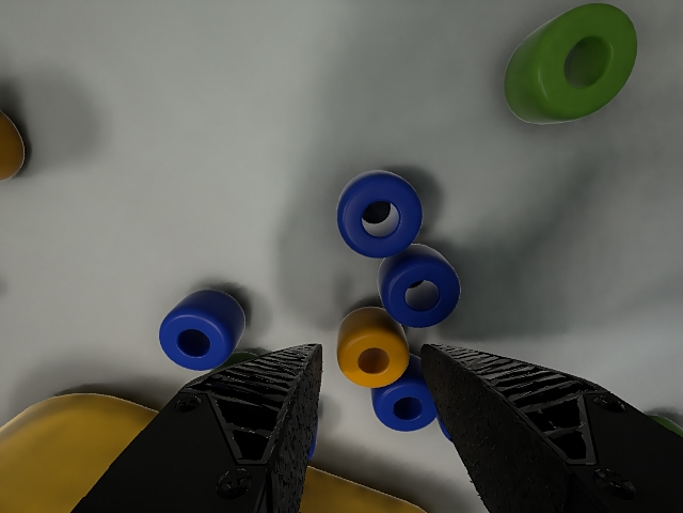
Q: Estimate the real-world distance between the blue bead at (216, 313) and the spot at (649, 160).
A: The real-world distance between the blue bead at (216, 313) and the spot at (649, 160) is approximately 163 mm.
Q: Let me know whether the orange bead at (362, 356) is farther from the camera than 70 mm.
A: yes
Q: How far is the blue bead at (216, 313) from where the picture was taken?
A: The depth of the blue bead at (216, 313) is 108 mm.
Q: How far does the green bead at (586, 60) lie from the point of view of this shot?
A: From the viewpoint of this photo, the green bead at (586, 60) is 86 mm away.
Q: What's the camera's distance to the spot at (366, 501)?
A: From where the picture was taken, the spot at (366, 501) is about 148 mm away.
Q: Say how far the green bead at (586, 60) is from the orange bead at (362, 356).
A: The vector from the green bead at (586, 60) to the orange bead at (362, 356) has a length of 120 mm.
